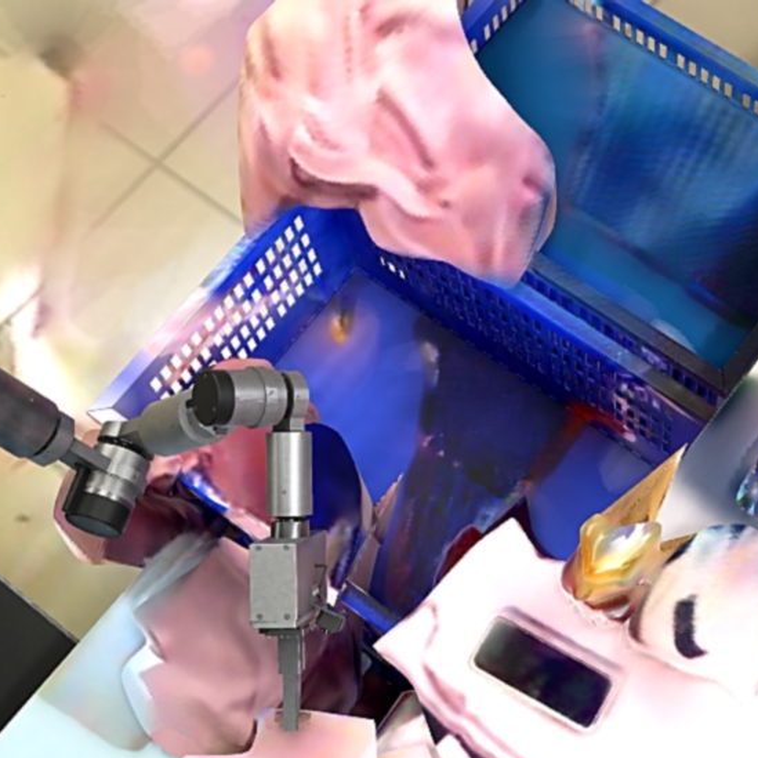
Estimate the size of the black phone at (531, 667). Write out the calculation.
Real size ≈ 15.2 cm
Endpoints: (480, 639), (604, 708)
Size in pixels = √((604 - 480)² + (708 - 639)²) = 142 px
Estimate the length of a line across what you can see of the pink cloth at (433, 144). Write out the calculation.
Real size ≈ 42.4 cm
Endpoints: (237, 144), (545, 144)
Size in pixels = 545 - 237 = 308 px
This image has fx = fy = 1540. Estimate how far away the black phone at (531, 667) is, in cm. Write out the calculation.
Distance = focal length × real size / size in pixels = 1540 × 15.2 / 142 = 164.8 cm
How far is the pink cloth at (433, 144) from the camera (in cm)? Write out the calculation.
Distance = focal length × real size / size in pixels = 1540 × 42.4 / 308 = 212.0 cm
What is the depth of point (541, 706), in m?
1.630
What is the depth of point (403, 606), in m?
2.145
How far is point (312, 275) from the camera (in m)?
2.229
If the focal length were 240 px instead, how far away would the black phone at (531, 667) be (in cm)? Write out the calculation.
Distance = focal length × real size / size in pixels = 240 × 15.2 / 142 = 25.7 cm
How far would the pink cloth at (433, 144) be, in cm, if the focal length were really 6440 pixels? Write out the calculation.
Distance = focal length × real size / size in pixels = 6440 × 42.4 / 308 = 886.5 cm
